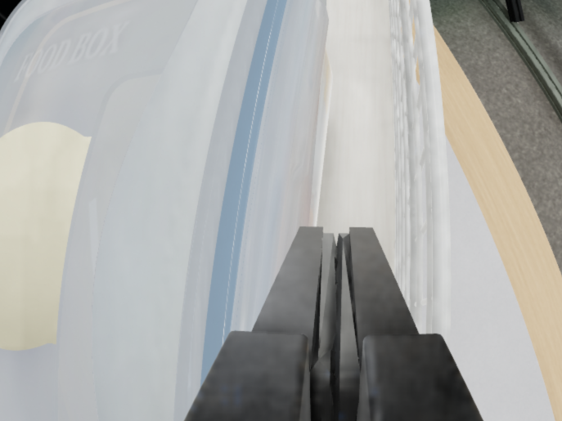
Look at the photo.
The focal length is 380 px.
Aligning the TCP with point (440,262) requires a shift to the right.
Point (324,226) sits 2.9 inches from the gripper's fingertips.
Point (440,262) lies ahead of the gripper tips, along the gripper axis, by 0.7 inches.
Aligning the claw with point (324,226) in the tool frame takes 0.2 inches to the left and 0.7 inches down.
